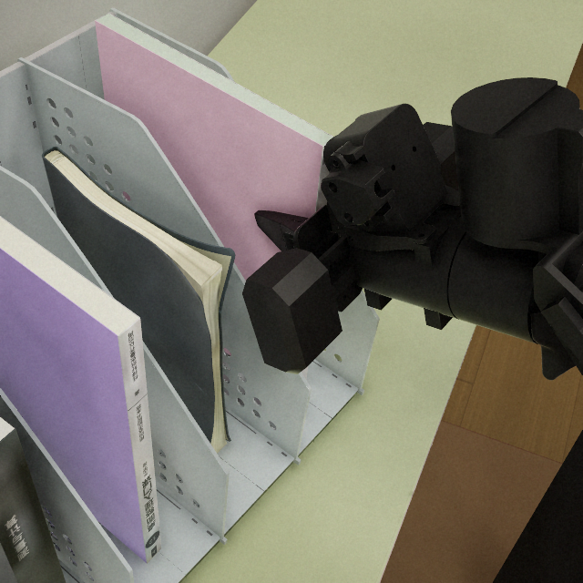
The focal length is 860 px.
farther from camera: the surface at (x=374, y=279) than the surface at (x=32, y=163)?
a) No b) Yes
a
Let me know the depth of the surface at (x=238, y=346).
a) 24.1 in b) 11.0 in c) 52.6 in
a
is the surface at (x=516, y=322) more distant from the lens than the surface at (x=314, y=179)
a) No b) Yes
a
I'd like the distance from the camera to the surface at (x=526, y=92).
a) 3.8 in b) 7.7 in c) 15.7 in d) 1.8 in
c
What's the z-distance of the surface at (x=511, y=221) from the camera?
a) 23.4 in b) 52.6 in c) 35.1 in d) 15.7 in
d
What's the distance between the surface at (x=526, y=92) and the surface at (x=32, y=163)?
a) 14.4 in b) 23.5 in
a
